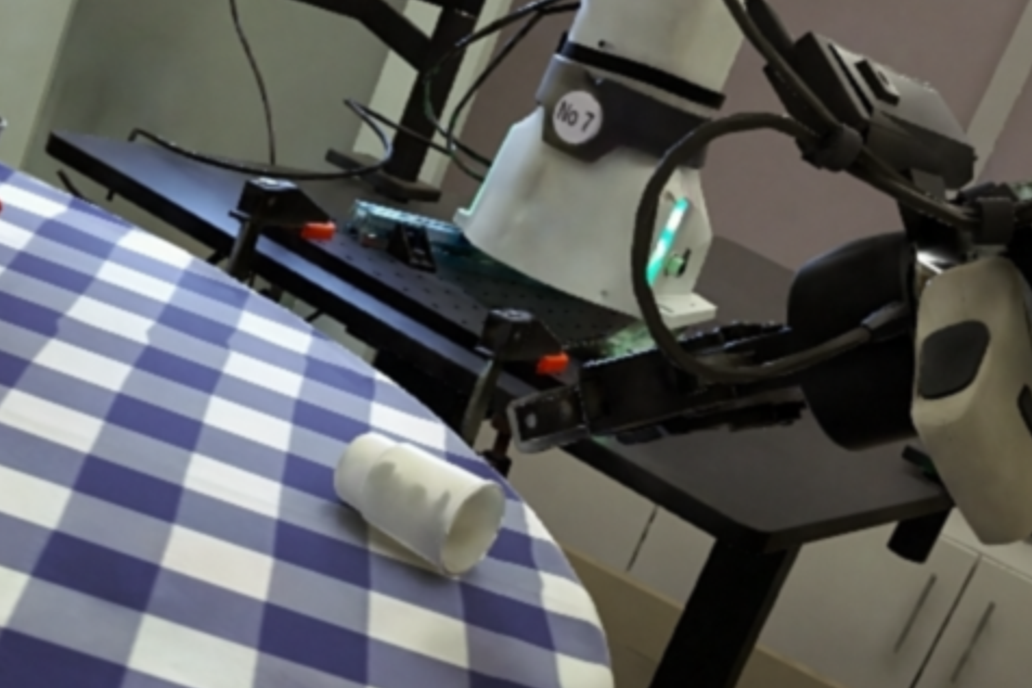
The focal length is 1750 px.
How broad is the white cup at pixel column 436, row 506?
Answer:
1.6 inches
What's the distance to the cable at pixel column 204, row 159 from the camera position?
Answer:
50.7 inches
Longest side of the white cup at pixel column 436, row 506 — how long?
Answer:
3.0 inches
